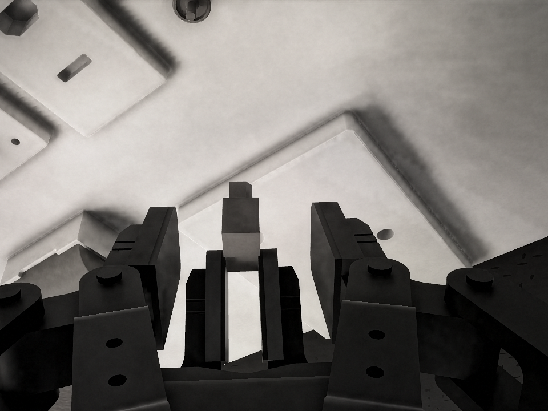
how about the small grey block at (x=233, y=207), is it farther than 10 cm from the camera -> Yes
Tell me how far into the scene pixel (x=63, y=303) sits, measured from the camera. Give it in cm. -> 11.4 cm
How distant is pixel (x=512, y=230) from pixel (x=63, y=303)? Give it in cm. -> 27.8 cm
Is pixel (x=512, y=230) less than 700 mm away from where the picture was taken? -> Yes
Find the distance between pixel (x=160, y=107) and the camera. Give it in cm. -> 24.9 cm
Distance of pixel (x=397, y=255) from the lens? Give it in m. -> 0.315 m
